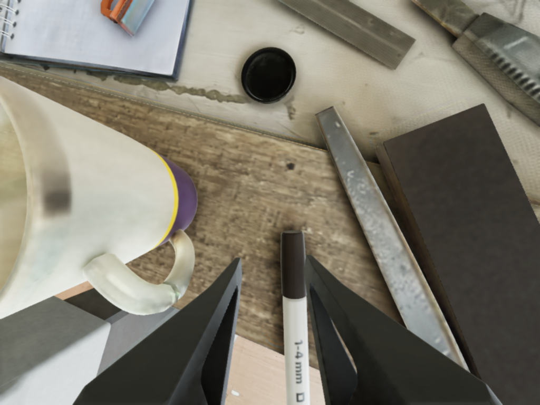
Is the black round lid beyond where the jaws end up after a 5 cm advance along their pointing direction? Yes.
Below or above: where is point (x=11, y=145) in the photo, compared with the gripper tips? In the photo, point (x=11, y=145) is above the gripper tips.
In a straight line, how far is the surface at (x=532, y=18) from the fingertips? The gap is 24.9 cm.
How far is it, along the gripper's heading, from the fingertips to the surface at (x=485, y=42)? The surface at (x=485, y=42): 7.8 cm.
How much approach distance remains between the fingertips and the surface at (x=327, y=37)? 11.8 cm from the fingertips.
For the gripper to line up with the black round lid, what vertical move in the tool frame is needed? Target offset 10.5 cm up.
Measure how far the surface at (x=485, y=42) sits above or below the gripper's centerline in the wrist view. It's 12.0 cm up.
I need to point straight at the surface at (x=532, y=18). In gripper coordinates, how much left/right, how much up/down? Shift 18.5 cm right and 13.8 cm up.
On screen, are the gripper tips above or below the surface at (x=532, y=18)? In the photo, the gripper tips are below the surface at (x=532, y=18).
